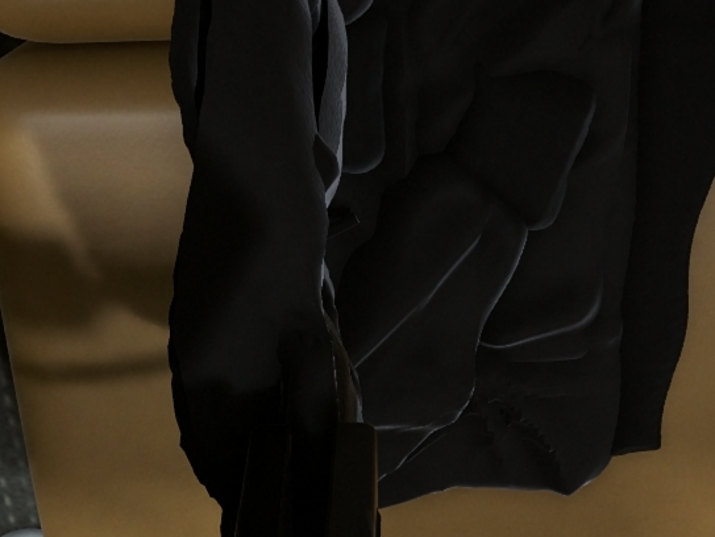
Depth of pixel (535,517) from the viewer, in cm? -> 49.0 centimeters
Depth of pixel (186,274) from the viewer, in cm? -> 14.6 centimeters
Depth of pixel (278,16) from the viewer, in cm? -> 15.6 centimeters
